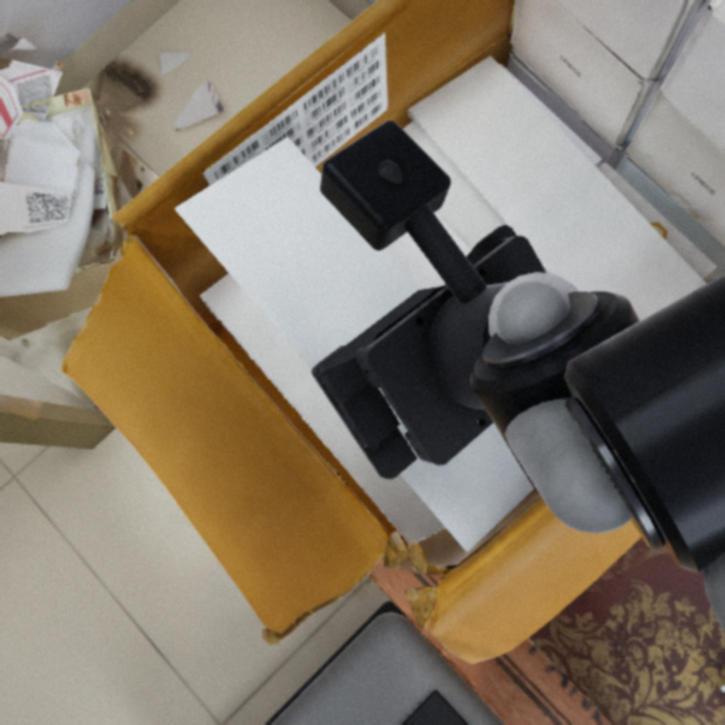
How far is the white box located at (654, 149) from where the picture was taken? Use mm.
577 mm
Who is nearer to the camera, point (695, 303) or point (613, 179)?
Point (695, 303)
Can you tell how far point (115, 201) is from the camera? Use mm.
1443 mm
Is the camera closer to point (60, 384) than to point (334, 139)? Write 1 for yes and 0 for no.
0
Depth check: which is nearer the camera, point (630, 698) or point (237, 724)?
Point (630, 698)
